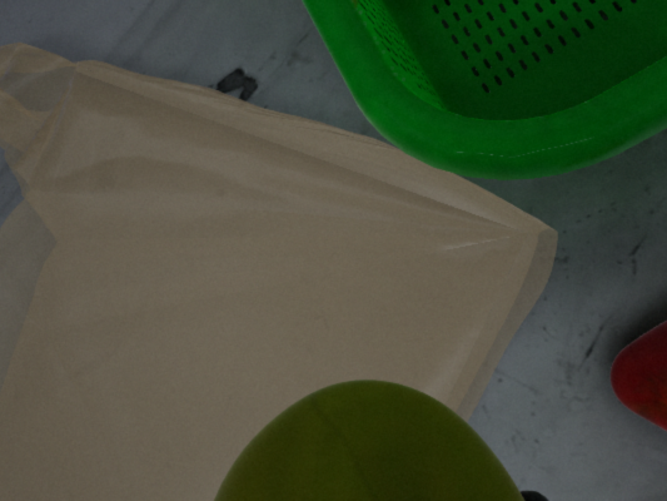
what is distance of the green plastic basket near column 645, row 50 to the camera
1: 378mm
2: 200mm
2
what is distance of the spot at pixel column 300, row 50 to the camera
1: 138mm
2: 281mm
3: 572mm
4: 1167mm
2
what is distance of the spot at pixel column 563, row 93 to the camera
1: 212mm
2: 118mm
1
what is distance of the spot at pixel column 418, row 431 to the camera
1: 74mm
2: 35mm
1
